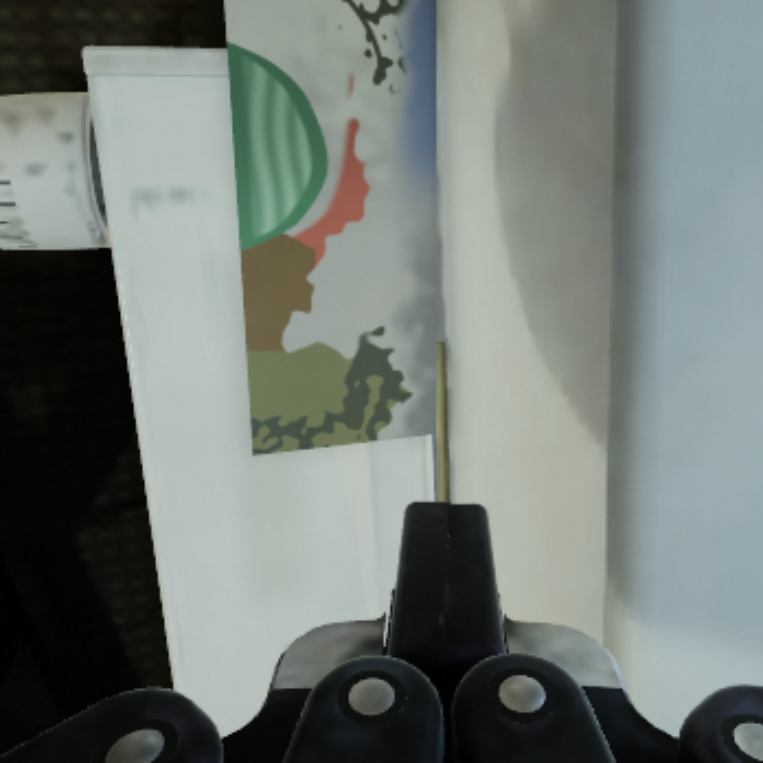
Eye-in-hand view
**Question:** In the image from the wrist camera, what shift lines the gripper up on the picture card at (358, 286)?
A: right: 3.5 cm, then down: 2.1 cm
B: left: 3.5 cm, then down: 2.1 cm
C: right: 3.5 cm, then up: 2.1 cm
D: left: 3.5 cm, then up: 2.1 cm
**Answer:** D

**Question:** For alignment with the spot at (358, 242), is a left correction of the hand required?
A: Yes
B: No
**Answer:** A

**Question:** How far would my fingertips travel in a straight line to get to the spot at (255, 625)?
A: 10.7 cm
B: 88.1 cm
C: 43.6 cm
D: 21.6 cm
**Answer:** D

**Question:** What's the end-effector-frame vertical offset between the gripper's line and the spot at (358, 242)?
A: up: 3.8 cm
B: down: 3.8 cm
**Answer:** A

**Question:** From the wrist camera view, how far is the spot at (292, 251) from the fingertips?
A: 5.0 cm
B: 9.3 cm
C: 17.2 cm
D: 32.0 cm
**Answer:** C

